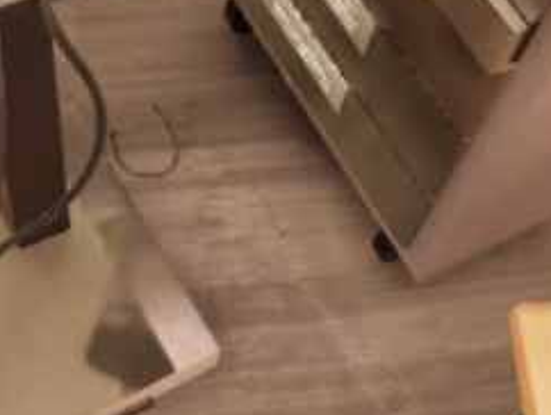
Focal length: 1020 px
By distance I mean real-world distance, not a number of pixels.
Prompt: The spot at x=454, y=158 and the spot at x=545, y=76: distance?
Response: About 21 centimetres

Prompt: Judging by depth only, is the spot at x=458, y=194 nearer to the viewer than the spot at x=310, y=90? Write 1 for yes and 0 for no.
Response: 1

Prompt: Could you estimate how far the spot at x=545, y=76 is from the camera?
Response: About 103 centimetres

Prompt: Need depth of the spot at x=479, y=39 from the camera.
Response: About 104 centimetres

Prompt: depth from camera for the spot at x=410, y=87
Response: About 124 centimetres

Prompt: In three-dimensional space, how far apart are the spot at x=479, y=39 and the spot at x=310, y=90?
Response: About 48 centimetres

